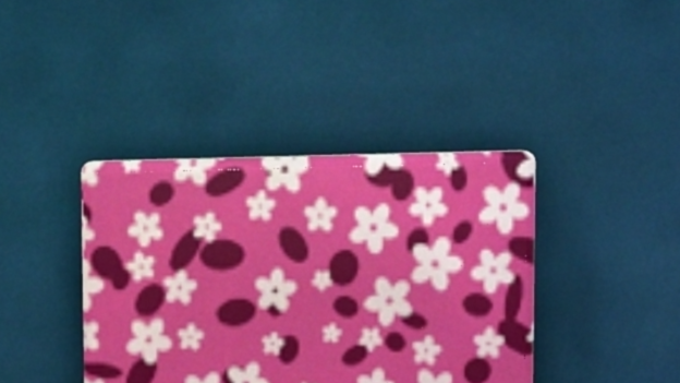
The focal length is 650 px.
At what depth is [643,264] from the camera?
0.344 feet

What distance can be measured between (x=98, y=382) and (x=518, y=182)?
0.060 meters

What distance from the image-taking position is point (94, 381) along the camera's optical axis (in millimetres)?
80

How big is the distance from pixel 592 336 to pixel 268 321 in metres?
0.053

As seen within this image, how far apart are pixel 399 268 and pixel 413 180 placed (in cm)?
1.2

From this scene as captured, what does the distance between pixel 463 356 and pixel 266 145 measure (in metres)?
0.041

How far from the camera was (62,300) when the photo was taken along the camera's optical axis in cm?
9.4

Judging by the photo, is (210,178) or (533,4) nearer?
(210,178)

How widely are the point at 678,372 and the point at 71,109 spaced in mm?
102

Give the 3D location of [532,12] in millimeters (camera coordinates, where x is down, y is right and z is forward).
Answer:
(-27, 29, 104)

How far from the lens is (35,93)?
95 mm

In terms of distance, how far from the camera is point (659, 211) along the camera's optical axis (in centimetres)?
10.5

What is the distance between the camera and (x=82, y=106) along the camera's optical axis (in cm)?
9.5

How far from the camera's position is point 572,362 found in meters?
0.103

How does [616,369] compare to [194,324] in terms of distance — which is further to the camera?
[616,369]

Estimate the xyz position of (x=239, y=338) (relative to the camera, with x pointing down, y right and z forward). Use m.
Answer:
(0.019, -0.013, 0.082)

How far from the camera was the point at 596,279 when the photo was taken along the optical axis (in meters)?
0.104

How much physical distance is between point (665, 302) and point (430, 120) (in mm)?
46

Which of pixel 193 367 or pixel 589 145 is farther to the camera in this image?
pixel 589 145

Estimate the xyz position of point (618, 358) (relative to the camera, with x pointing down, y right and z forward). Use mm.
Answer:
(26, 43, 104)

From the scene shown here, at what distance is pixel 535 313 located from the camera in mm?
103
